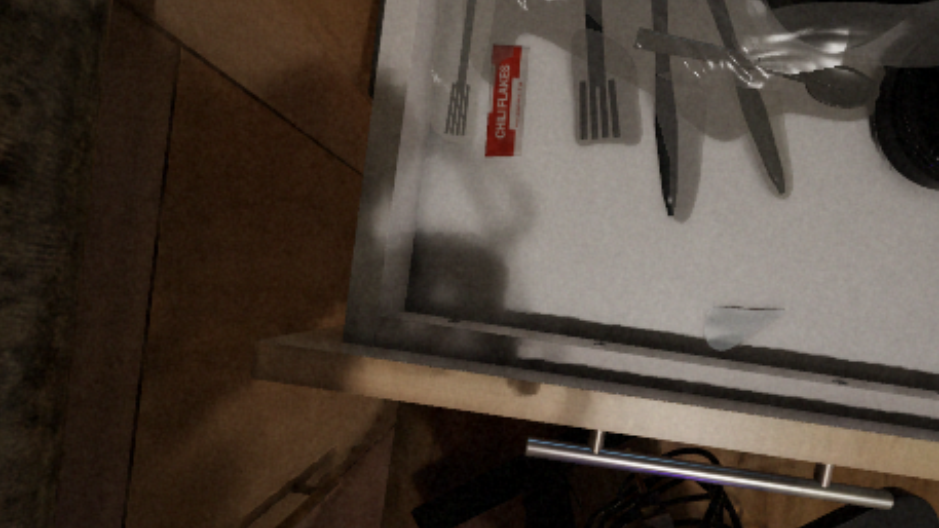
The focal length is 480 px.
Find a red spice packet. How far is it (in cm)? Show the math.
Position in the image: (500, 118)
Opposite edges: (503, 155), (510, 57)
Apparent span = sqrt((510 - 503)**2 + (155 - 57)**2) = 98 px
Real span ~ 5.8 cm
Distance from the camera = focal length * real span / apparent span = 480 * 5.8 / 98 = 28.4 cm
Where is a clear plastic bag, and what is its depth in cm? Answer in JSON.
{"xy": [800, 50], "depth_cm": 26.6}
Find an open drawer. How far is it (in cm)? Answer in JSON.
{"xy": [921, 331], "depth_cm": 30.1}
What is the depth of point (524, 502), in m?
0.751
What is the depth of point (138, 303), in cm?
27.1
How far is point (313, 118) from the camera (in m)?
0.433
